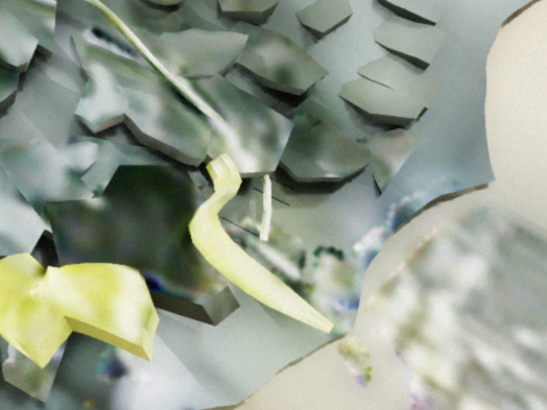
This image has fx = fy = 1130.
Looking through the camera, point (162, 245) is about 22.2 cm away.
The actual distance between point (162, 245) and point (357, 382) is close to 5.3 cm.
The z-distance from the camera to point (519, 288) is 25.9 cm.
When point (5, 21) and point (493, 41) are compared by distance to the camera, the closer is point (5, 21).
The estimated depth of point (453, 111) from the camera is 27.2 cm.
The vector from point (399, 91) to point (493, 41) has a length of 3.4 cm.
